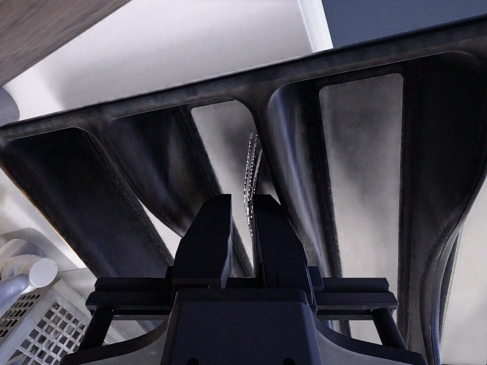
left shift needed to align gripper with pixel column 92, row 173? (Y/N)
Y.
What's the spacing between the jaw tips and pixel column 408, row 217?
8.4 centimeters.
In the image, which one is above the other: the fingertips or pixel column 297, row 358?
The fingertips.
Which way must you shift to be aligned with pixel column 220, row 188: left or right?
Left.
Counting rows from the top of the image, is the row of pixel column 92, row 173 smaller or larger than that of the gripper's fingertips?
Smaller.
